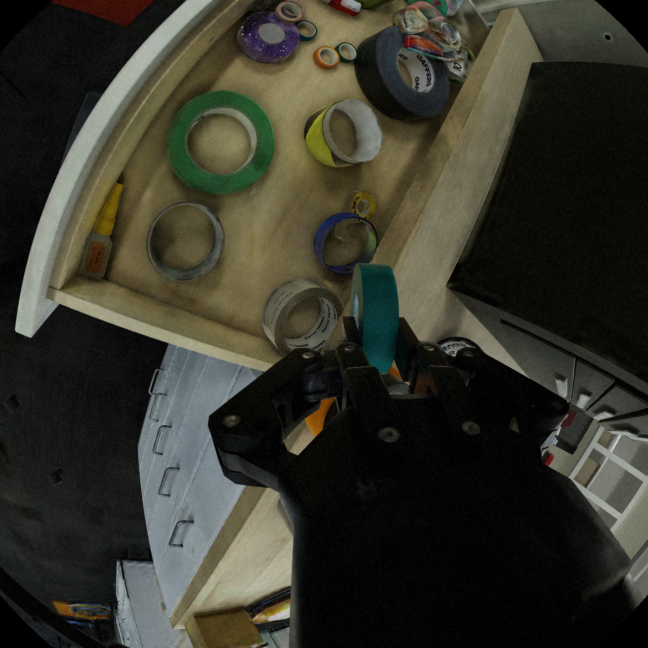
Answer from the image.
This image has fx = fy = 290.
The sideways correction needed to align the end effector with the striped tape roll @ column 320, row 130 is 1.3 in to the left.
Before approaching the black tape @ column 393, row 100, the arm must first move 2.6 in to the right and 8.9 in up.
The in-plane displacement between the gripper axis and the large green tape roll @ column 217, row 99 amounts to 5.5 in to the left and 7.7 in up.
